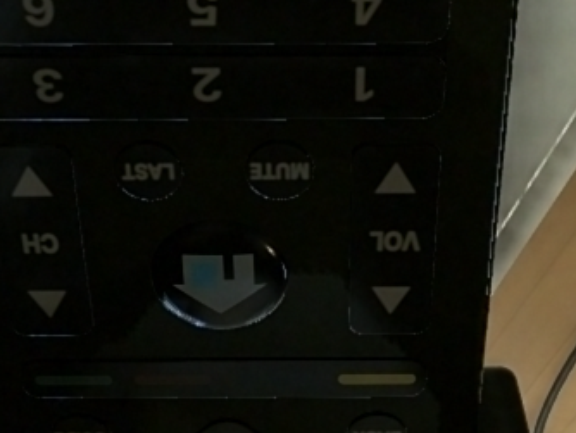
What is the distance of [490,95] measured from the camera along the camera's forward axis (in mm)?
103

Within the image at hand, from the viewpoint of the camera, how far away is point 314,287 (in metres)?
0.12

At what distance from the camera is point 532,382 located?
3.429 ft

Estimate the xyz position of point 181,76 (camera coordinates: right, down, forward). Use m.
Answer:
(-0.009, -0.012, 0.102)

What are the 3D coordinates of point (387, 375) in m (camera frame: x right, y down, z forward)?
(0.010, 0.016, 0.122)

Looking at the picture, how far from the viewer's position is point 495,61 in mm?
101

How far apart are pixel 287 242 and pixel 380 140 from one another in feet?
0.05

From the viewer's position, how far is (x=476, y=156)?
0.11 metres

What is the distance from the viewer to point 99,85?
102 mm

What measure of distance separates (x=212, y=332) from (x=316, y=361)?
11mm

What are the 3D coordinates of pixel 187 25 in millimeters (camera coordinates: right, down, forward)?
(-9, -16, 99)

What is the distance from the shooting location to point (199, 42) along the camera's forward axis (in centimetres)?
10.0

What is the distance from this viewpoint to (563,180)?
0.508 feet

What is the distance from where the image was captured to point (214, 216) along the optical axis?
0.11m
